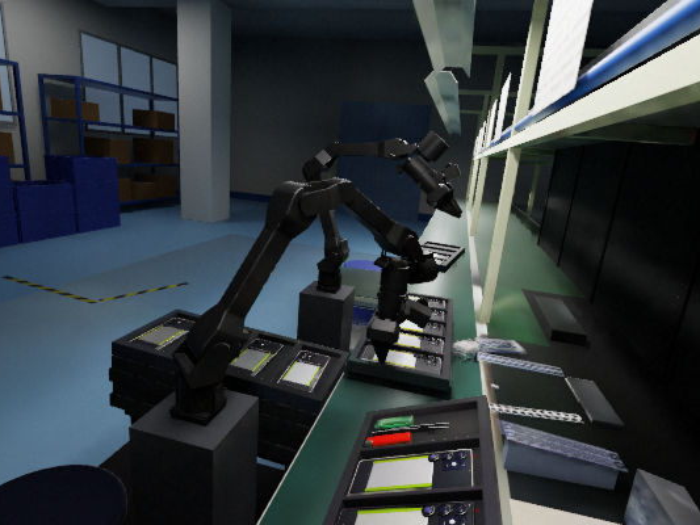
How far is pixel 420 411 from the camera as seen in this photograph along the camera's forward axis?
0.695m

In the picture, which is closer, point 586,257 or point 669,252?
point 669,252

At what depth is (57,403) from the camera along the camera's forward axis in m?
1.780

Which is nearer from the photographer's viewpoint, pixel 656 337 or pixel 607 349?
pixel 656 337

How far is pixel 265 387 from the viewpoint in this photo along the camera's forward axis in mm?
856

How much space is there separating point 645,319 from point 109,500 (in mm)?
1345

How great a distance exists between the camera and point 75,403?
179.0cm

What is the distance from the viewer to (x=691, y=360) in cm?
89.2

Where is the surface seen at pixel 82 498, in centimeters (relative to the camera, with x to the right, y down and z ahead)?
(-52.5, 46.2, 81.7)

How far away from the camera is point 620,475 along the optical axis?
2.168 feet

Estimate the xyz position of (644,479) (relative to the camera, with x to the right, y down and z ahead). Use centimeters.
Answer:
(38.2, 28.2, 53.5)

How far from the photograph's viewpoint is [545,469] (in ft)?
2.102

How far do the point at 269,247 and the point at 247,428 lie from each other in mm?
305

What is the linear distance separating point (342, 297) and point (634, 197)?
0.975 m

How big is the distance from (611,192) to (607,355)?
0.700m

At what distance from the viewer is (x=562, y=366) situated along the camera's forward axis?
3.331 feet
